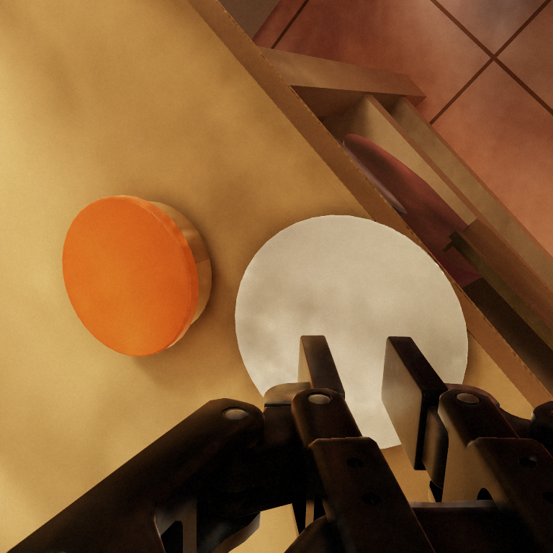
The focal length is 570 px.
Find the depth of the small orange container seen at 142,281. I need it in inches. Number only.
Answer: 10.5
Find the depth of the spot at pixel 345,380. I need it in inches. Number only.
Answer: 10.0
Find the depth of the spot at pixel 183,511. I need it in inches. Number only.
Answer: 3.8
Find the depth of the spot at pixel 499,543. I need it in inches. Number only.
Answer: 3.4
Find the depth of the spot at pixel 286,337. I need it in inches. Number only.
Answer: 10.3
Find the depth of the spot at pixel 210,415. I need it in inches. Number only.
Answer: 4.5
Estimate the distance from the camera to the spot at pixel 309,443. I need it in inches. Number only.
Answer: 4.1
Could you estimate how far the spot at pixel 371,347 is from the camera in inches? Number only.
Answer: 9.7
